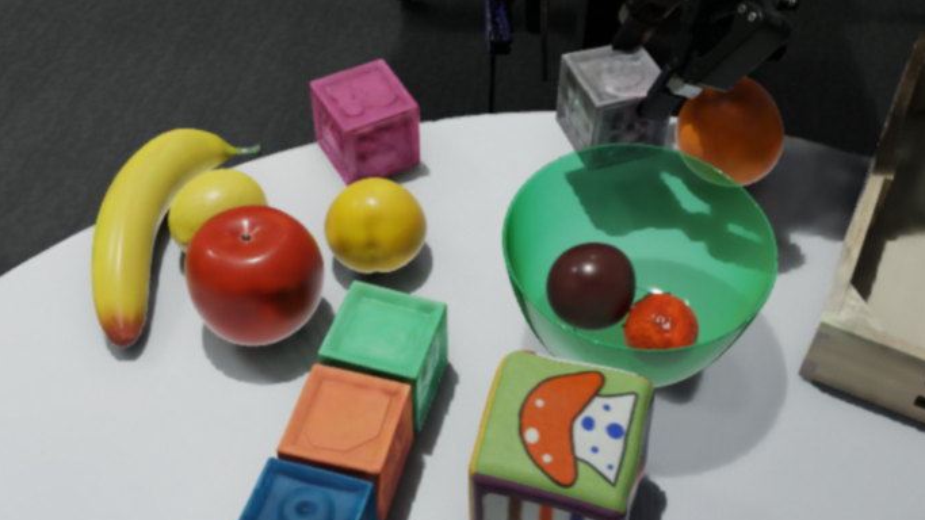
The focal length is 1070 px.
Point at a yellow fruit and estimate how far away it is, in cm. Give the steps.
Position in the image: (396, 221)
Opposite edges: (340, 261), (409, 192)
Span in the image = sqrt((409 - 340)**2 + (261 - 192)**2) = 98 px
Actual span ~ 5.9 cm
Distance from the camera = focal length * actual span / span in the image = 1070 * 5.9 / 98 = 64.4 cm
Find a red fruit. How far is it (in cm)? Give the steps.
Position in the image: (243, 255)
Opposite edges: (238, 205), (272, 342)
Span in the image = sqrt((272 - 238)**2 + (342 - 205)**2) = 141 px
Actual span ~ 7.9 cm
Distance from the camera = focal length * actual span / span in the image = 1070 * 7.9 / 141 = 60.0 cm
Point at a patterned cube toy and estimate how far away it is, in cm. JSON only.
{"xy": [558, 451], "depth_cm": 50.0}
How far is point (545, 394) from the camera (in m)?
0.519
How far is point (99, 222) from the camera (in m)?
0.632
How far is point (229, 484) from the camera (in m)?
0.565
